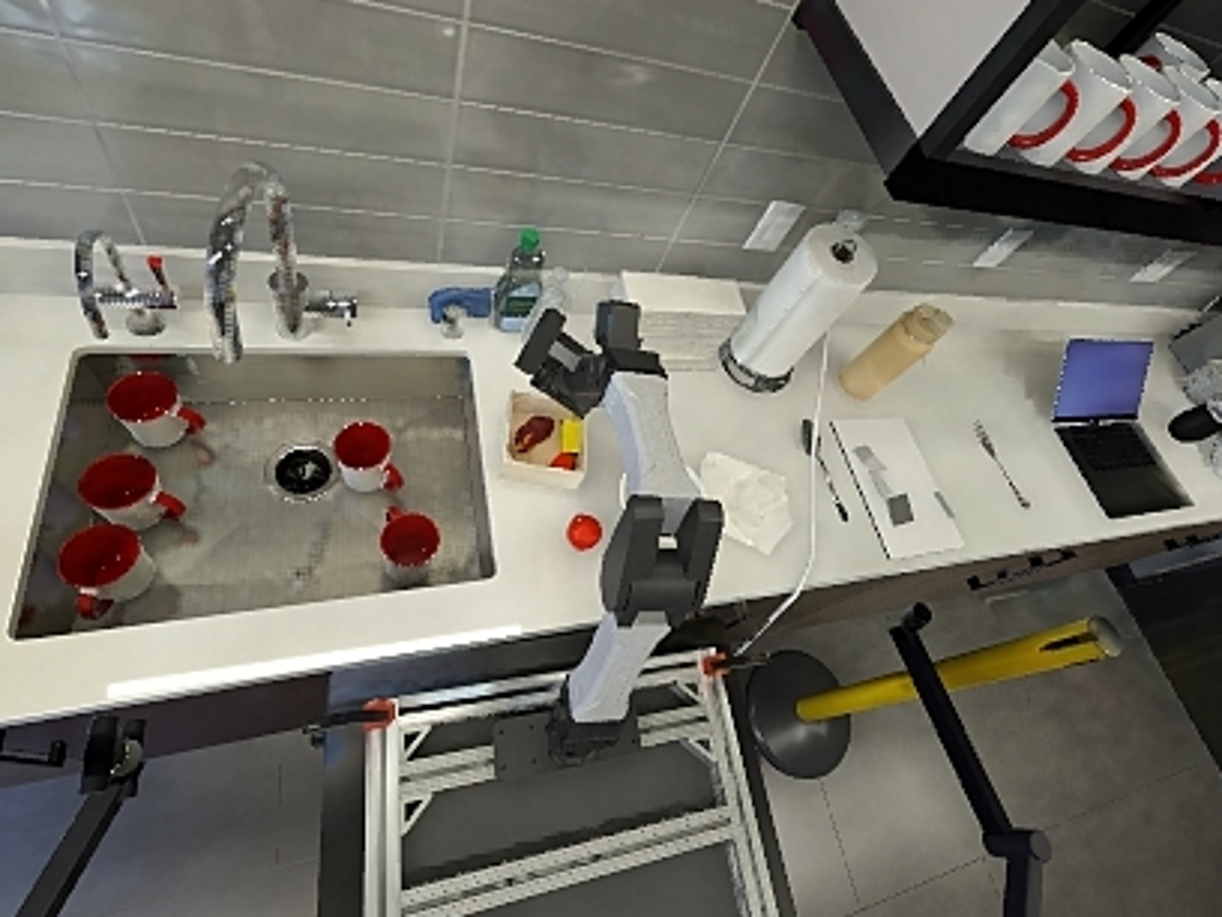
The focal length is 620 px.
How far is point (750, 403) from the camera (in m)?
1.268
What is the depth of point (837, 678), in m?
1.965
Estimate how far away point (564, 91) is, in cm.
83.4
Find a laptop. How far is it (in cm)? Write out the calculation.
Position in the image: (1112, 471)
Edges: (1090, 338), (1136, 515)
Size in the image = √((1136 − 1090)² + (515 − 338)²) = 183 px
Physical size ≈ 43.3 cm
Depth = focal length × physical size / size in the image = 620 × 43.3 / 183 = 146.7 cm
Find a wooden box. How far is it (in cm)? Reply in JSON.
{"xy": [537, 459], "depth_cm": 104.1}
